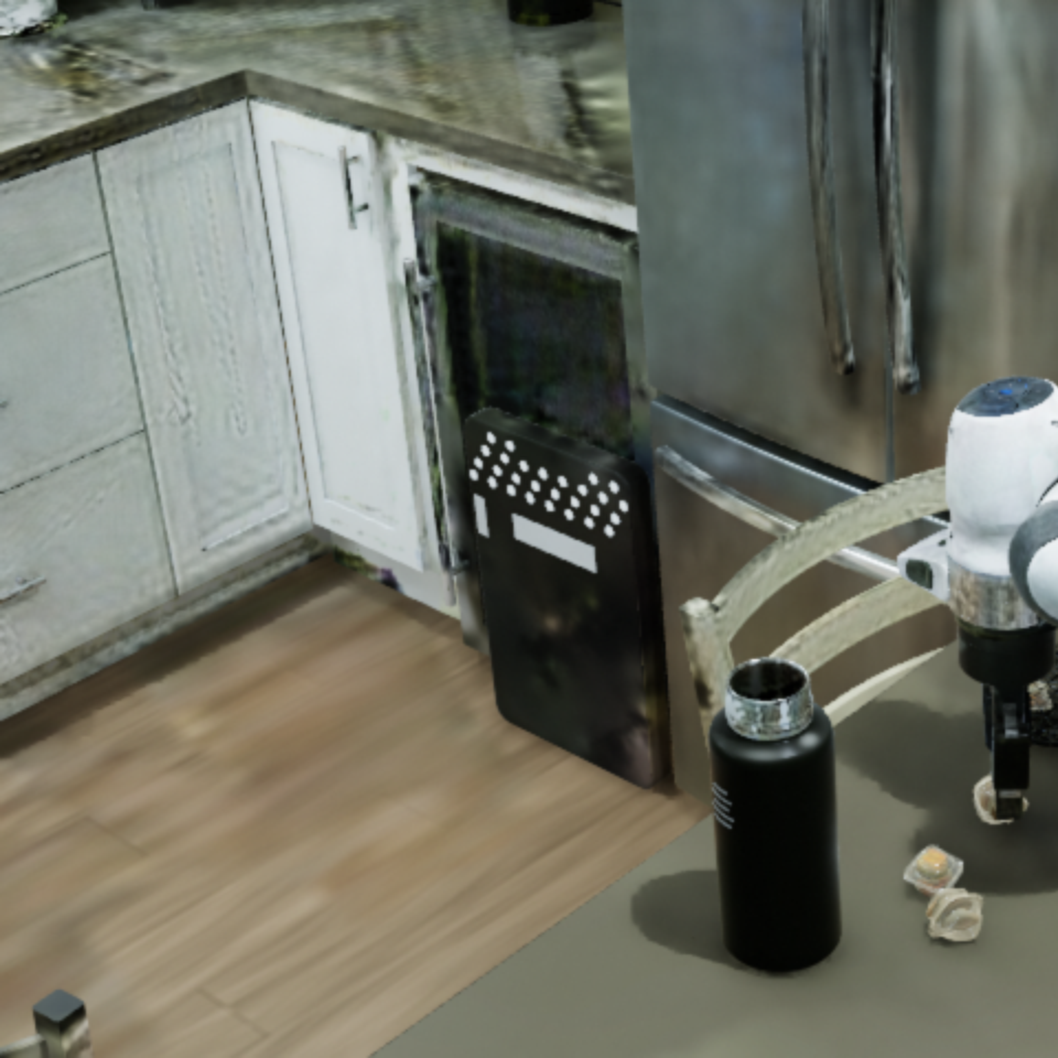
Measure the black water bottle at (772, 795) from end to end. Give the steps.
Physical size ≈ 23.5 cm
Opposite edges: (767, 657), (780, 971)
Size in the image = √((780 - 767)² + (971 - 657)²) = 314 px
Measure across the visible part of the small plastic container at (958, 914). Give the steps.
Physical size ≈ 4.1 cm
Opposite edges: (925, 914), (980, 914)
Size in the image = 980 - 925 = 55 px
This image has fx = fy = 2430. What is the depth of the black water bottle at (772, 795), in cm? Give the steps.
Depth = focal length × physical size / size in the image = 2430 × 23.5 / 314 = 181.9 cm
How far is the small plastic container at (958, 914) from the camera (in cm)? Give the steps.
Depth = focal length × physical size / size in the image = 2430 × 4.1 / 55 = 181.1 cm
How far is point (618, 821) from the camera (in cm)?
352.9
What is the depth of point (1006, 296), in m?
2.676
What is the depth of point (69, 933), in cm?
337.1
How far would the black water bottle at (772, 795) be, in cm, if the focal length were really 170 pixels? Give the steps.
Depth = focal length × physical size / size in the image = 170 × 23.5 / 314 = 12.7 cm
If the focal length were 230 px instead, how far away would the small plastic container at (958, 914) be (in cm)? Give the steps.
Depth = focal length × physical size / size in the image = 230 × 4.1 / 55 = 17.1 cm
